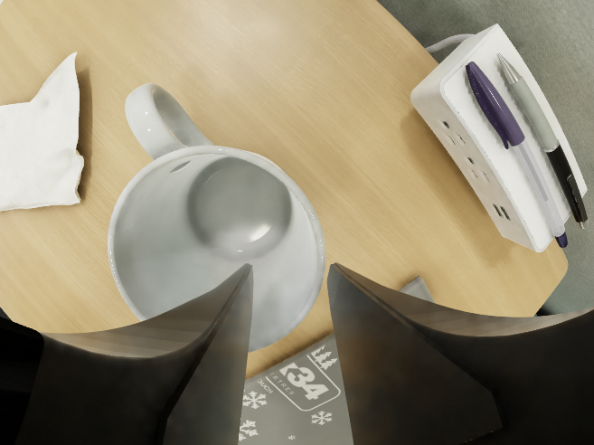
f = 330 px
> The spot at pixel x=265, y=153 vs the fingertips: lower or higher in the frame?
In the frame, the spot at pixel x=265, y=153 appears higher than the fingertips.
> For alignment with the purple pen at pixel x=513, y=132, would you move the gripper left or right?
Easy: right.
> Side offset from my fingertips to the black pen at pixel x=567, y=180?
For the black pen at pixel x=567, y=180: 18.2 centimetres to the right.
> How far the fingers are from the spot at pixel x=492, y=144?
About 14.0 centimetres.
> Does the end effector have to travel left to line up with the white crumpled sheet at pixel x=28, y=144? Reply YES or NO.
YES
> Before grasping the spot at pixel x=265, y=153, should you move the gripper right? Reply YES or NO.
NO
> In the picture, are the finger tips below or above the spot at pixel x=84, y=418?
In the picture, the finger tips are above the spot at pixel x=84, y=418.
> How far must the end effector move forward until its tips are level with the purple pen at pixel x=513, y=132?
6.3 centimetres more.
